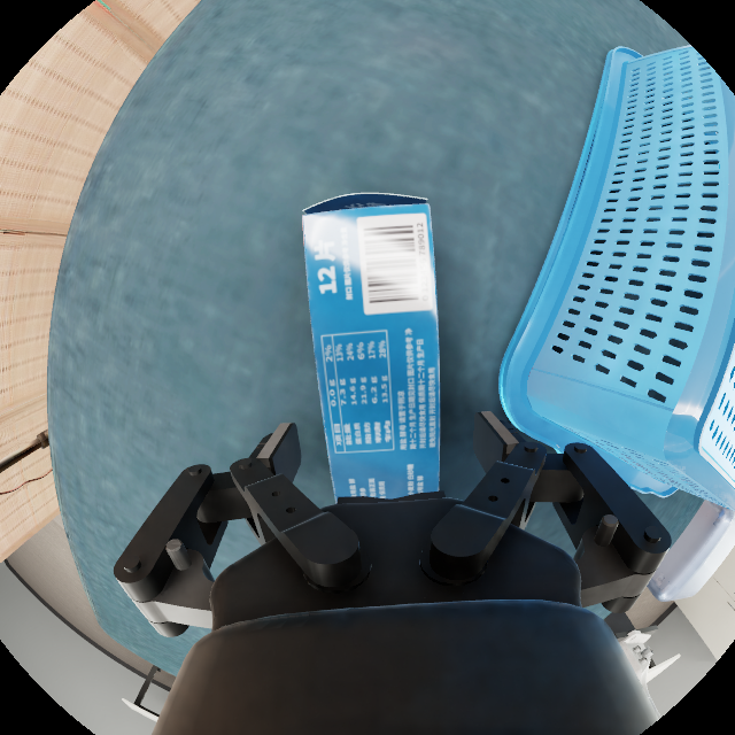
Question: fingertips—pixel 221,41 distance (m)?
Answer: ~0.289 meters

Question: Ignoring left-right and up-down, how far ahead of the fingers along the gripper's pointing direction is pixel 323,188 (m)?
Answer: ~0.026 meters

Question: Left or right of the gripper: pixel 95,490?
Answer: left

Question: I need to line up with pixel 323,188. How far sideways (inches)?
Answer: left 1.3 inches

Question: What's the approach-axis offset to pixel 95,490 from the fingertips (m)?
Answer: ~0.026 meters

